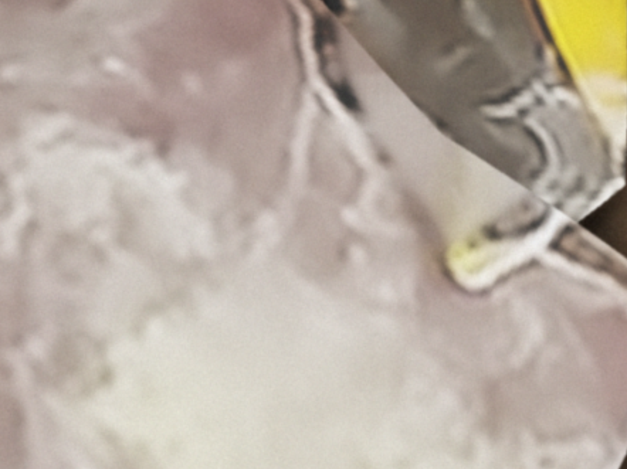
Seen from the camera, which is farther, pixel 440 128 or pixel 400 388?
pixel 440 128

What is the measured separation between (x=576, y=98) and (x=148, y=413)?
0.087 m

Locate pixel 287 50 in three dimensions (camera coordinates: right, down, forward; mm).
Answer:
(-4, -26, 189)

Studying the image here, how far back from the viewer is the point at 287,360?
170 mm

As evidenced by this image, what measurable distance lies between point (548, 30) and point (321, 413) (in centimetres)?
7.8

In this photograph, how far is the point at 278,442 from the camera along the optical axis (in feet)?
0.543

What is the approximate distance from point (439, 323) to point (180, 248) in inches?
1.42

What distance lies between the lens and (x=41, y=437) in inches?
6.05

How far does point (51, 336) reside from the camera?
0.159 m

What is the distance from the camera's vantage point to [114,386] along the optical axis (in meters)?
0.160

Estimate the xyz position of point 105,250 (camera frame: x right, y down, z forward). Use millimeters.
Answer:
(-26, 2, 167)

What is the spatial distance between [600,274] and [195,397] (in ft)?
0.210

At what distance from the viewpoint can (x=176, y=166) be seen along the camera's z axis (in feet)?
0.577

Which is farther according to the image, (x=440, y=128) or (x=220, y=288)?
(x=440, y=128)

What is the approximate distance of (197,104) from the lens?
0.594ft

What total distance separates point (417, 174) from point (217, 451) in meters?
0.050

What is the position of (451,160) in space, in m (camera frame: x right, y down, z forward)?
(0.019, -0.010, 0.192)

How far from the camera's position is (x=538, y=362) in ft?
0.606

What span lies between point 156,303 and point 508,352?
0.049m

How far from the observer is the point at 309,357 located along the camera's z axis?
0.563 feet
